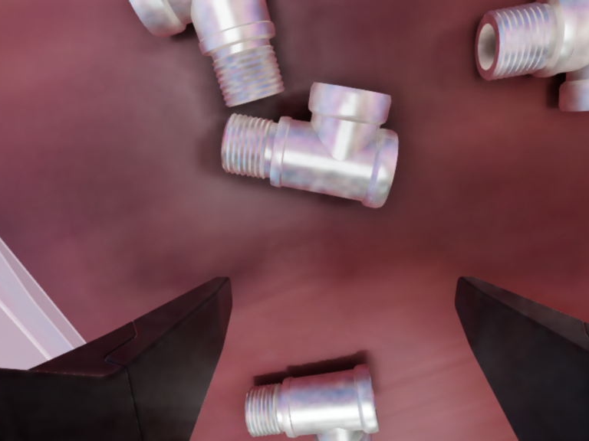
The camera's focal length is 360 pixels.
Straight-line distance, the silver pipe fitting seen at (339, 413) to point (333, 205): 82 mm.
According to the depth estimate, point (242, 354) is 159 mm from the camera.
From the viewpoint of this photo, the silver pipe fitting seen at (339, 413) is 139 mm away.
